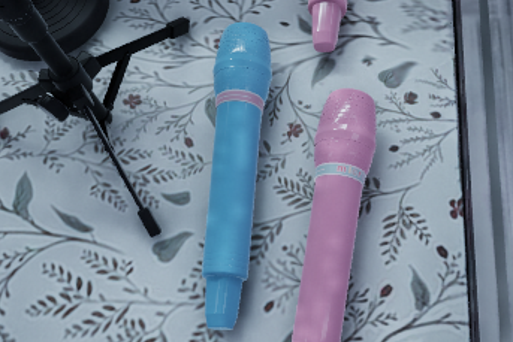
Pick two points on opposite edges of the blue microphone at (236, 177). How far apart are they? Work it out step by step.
True span ≈ 23.3 cm
Edges: (228, 329), (245, 22)
Span in pixels = √((245 - 228)² + (329 - 22)²) = 307 px
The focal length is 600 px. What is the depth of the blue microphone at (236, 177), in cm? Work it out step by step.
Distance = focal length · true span / span in pixels = 600 · 23.3 / 307 = 45.5 cm
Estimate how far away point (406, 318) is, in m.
0.424
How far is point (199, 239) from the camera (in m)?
0.453
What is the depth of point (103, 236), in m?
0.459
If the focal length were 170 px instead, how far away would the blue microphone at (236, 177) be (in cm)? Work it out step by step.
Distance = focal length · true span / span in pixels = 170 · 23.3 / 307 = 12.9 cm
